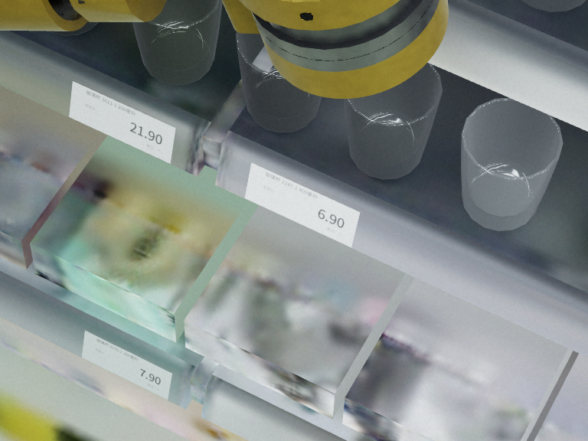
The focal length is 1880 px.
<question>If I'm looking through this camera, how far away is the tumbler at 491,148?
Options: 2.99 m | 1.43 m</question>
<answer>1.43 m</answer>
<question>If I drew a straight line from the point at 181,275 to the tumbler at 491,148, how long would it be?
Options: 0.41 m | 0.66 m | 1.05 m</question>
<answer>0.41 m</answer>
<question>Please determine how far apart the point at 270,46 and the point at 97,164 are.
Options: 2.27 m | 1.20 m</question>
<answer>1.20 m</answer>
